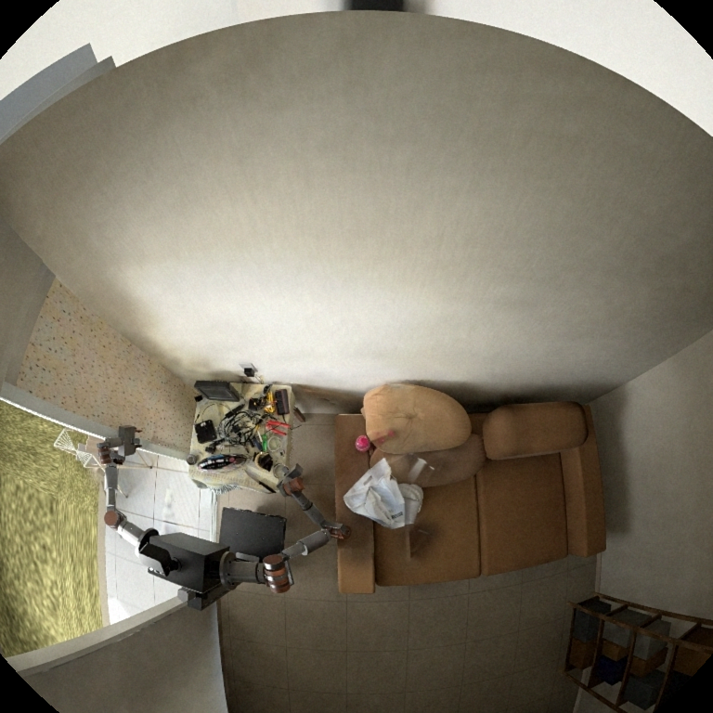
(1) How far off is the sofa cushion at (x=427, y=413) from whoever took this picture, in centimetres? Just the number.
Solution: 180
(2) how far away is the dark grey router at (x=232, y=395) from the camera in this shot
Report lengths in centimetres. Just the number.
Solution: 178
(3) Give me the range from the camera to the white plastic bag at (x=371, y=500). Report lengths in centimetres. Just the number.
Solution: 173
(4) camera to the spot at pixel (x=473, y=389) distance pls
Report lengths in centimetres. Just the number.
Solution: 206
(5) depth of the spot at pixel (x=171, y=486)
Report lengths in centimetres. Just the number.
Solution: 241
(6) Guess how far the spot at pixel (x=209, y=550) is from the lens. Report lengths in centimetres. Just the number.
Solution: 111
